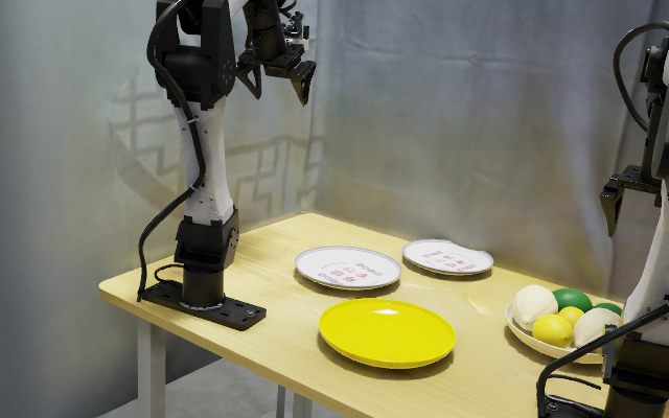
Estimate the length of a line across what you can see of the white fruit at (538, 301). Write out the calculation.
Real span ≈ 6.8 cm
Edges: (514, 317), (552, 293)
Span in the image = √((552 - 514)² + (317 - 293)²) = 45 px
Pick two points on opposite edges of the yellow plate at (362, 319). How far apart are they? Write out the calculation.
Real span ≈ 20.0 cm
Edges: (318, 325), (455, 341)
Span in the image = √((455 - 318)² + (341 - 325)²) = 138 px
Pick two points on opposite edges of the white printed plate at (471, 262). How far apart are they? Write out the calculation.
Real span ≈ 17.8 cm
Edges: (402, 249), (493, 264)
Span in the image = √((493 - 402)² + (264 - 249)²) = 92 px
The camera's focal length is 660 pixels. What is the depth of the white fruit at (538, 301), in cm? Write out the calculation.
Depth = focal length · real span / span in the image = 660 · 6.8 / 45 = 99.7 cm
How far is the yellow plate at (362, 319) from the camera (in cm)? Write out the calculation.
Depth = focal length · real span / span in the image = 660 · 20.0 / 138 = 95.7 cm
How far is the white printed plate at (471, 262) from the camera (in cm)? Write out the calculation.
Depth = focal length · real span / span in the image = 660 · 17.8 / 92 = 127.7 cm
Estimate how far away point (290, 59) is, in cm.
111.3
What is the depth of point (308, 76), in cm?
116.5
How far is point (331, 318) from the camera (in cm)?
100.8
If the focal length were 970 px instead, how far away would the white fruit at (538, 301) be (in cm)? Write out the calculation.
Depth = focal length · real span / span in the image = 970 · 6.8 / 45 = 146.6 cm
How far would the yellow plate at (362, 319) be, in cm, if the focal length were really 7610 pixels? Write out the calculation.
Depth = focal length · real span / span in the image = 7610 · 20.0 / 138 = 1102.9 cm
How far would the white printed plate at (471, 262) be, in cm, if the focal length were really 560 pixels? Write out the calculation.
Depth = focal length · real span / span in the image = 560 · 17.8 / 92 = 108.3 cm
